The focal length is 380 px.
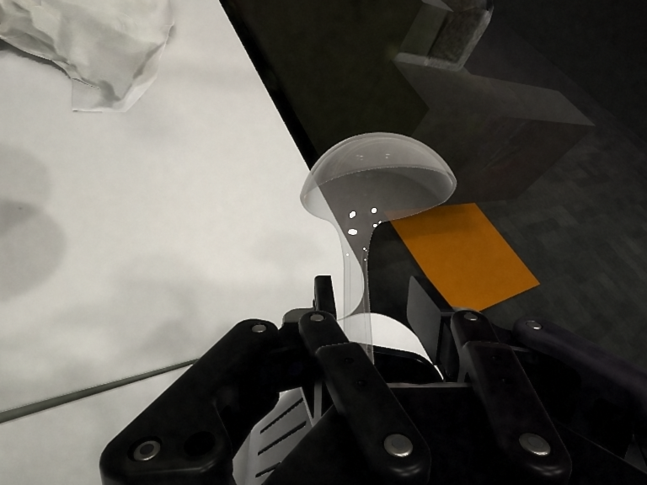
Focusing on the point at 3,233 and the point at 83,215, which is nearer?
the point at 3,233

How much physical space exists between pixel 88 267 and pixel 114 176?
0.294 feet

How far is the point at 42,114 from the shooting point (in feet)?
1.048

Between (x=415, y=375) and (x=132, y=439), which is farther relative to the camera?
(x=415, y=375)

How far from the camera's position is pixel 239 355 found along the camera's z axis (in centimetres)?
10.0

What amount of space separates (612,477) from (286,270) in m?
0.262

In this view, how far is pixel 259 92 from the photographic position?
467 mm

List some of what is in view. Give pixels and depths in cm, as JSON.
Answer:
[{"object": "clear spoon", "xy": [409, 172], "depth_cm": 15.9}]

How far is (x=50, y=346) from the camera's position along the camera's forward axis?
220 mm

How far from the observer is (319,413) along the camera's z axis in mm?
101

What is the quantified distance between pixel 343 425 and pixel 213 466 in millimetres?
27

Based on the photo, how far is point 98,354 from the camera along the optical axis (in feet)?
0.743

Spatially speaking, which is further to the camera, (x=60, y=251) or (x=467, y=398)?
(x=60, y=251)

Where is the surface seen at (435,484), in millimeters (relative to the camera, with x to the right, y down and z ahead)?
(20, 44, 68)

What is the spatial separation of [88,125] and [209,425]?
0.345 metres

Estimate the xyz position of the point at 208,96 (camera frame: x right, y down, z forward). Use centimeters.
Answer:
(-12.9, -16.5, 42.2)

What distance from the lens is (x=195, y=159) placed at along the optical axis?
355 millimetres

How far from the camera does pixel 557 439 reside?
70mm
